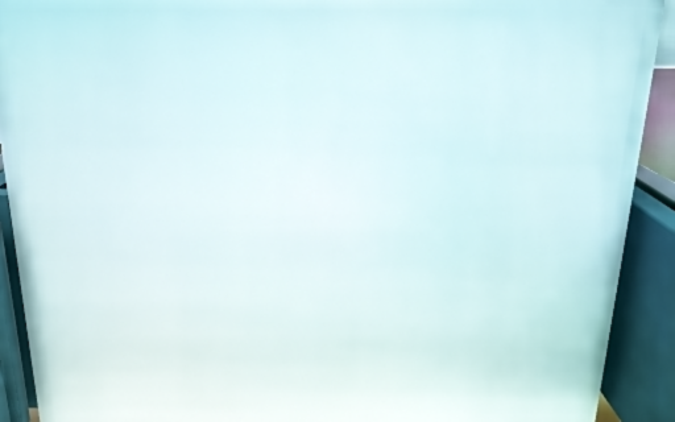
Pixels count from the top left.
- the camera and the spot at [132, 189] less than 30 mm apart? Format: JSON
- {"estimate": false}
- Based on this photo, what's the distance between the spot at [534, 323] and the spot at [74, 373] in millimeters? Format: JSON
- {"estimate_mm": 48}
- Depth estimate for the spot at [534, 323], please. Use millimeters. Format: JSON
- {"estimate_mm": 71}
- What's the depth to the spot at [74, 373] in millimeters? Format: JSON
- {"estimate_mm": 71}
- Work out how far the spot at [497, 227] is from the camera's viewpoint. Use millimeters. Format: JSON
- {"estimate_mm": 67}
